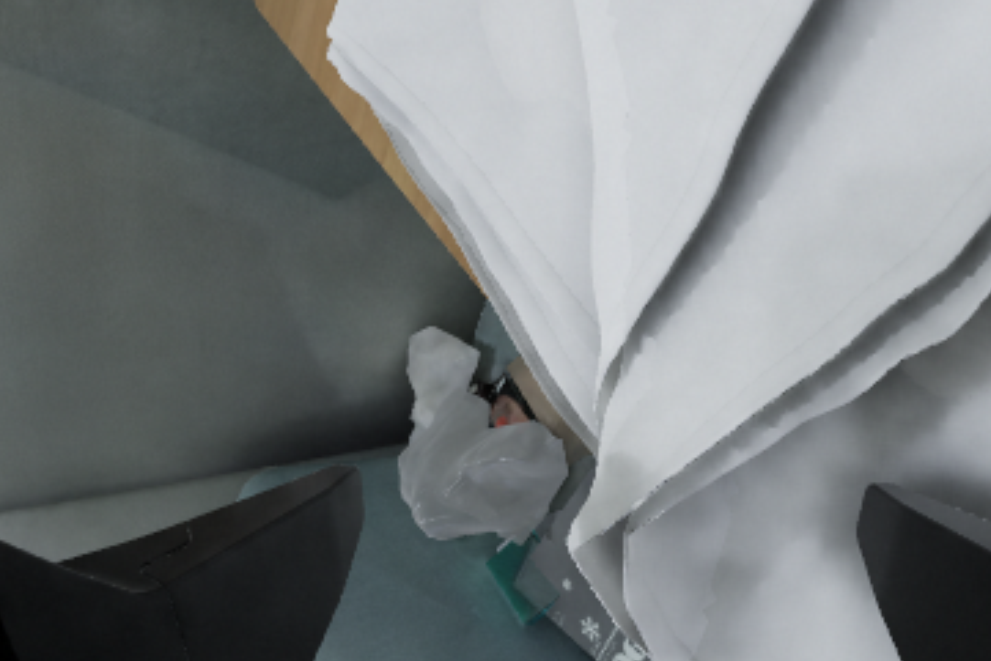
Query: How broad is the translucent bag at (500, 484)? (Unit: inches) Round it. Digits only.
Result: 5
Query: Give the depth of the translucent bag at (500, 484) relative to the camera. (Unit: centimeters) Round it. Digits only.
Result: 59
